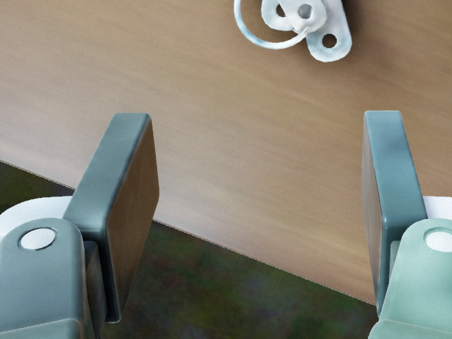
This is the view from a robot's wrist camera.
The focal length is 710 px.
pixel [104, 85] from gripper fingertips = 8.7 centimeters
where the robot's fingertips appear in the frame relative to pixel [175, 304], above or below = above
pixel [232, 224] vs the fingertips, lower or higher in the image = lower
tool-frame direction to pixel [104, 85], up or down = down
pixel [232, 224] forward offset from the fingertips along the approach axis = 5.9 centimeters
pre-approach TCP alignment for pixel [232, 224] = left 1.4 centimeters, down 6.4 centimeters
